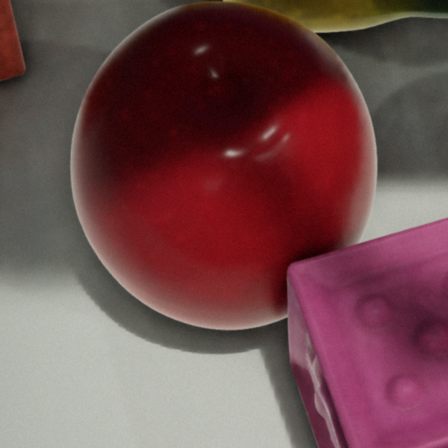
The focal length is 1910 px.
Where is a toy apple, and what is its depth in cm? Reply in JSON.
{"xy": [186, 120], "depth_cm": 42.8}
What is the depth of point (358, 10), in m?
0.502
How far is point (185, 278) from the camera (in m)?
0.440
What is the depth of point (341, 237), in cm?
44.8
